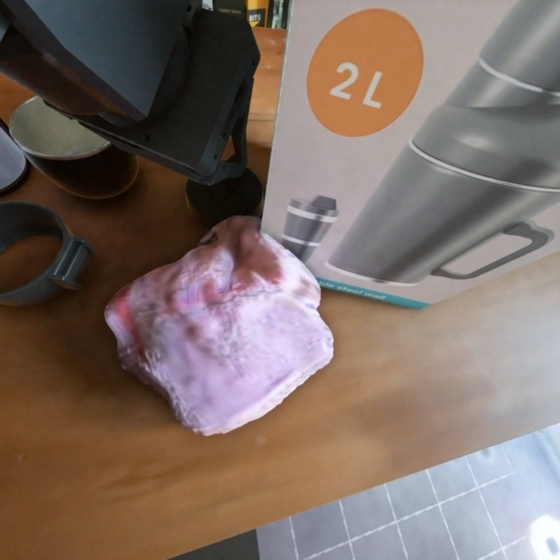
Find the distance between the spot at pixel (370, 17) and the camera. Report lengths in centimeters.
Answer: ~6.7 centimeters
What's the distance to the spot at pixel (51, 394) from the camera position? Report lengths in centimeters.
Answer: ~16.7 centimeters
Is the distance from the camera to the dark grey plastic ring at (77, 250) smaller than the distance from the camera to the pink cloth at (229, 367)? Reply YES or NO.
Answer: NO
Which is farther out, the spot at pixel (156, 371) or the spot at pixel (444, 162)?
Answer: the spot at pixel (156, 371)
Which one is more distant from the lens: the spot at pixel (394, 80) or the spot at pixel (346, 244)?
Answer: the spot at pixel (346, 244)
Report the depth value at the spot at pixel (240, 56). Report lengths in centimeters.
Answer: ~10.7 centimeters
